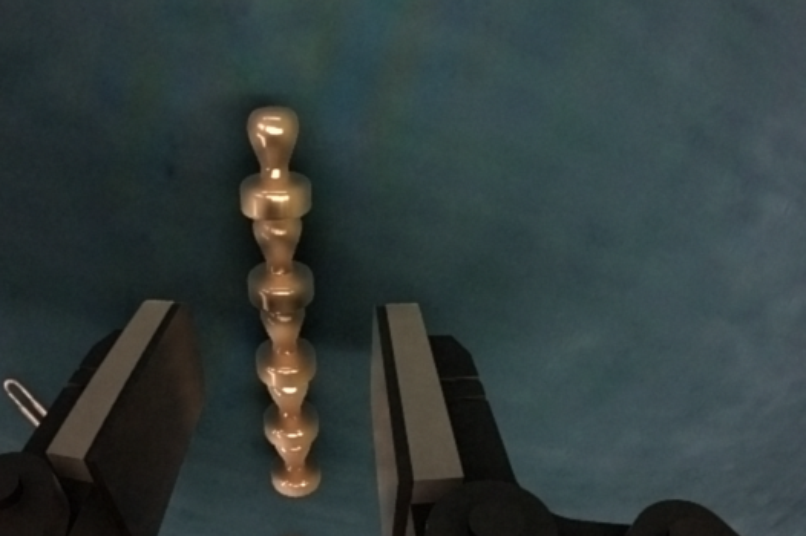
pointing line of jaws within 10 millimetres of the beaded rod at (278, 216)
No.
pointing line of jaws within 20 millimetres of the spot at (518, 357)
No.
pointing line of jaws within 40 millimetres of the spot at (6, 5)
No.
pointing line of jaws within 40 millimetres of the spot at (610, 438)
No.
Please tell me the depth of the spot at (610, 438) as seen from the camera. Don't use digits.
One hundred ten millimetres.
